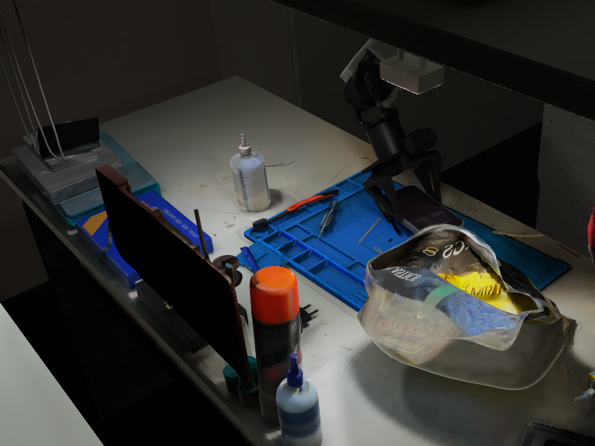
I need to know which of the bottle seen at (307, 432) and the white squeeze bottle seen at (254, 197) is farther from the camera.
the white squeeze bottle
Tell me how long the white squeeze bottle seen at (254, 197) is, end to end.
103mm
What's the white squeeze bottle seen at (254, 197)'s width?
58mm
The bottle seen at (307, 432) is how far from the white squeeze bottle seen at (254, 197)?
548mm
